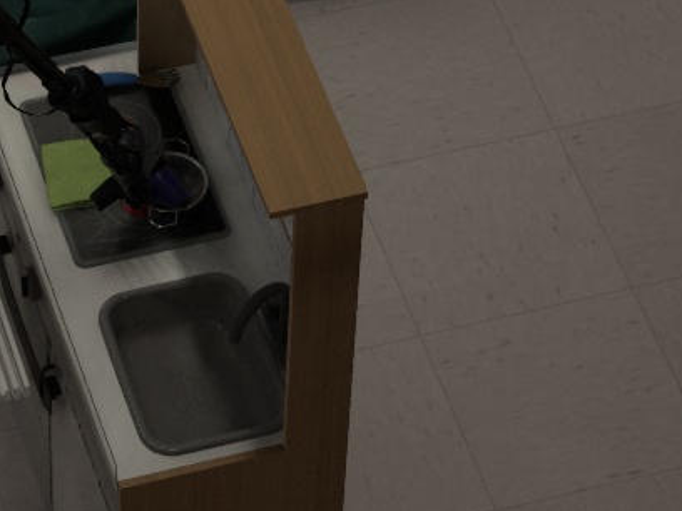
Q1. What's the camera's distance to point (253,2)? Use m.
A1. about 4.17 m

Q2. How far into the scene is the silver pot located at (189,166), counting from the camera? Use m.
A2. about 4.53 m

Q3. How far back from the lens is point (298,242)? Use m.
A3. about 4.03 m

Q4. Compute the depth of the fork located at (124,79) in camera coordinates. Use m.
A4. about 4.64 m

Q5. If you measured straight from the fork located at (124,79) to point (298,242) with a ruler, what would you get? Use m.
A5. about 0.68 m

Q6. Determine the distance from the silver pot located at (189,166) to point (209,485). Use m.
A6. about 0.43 m

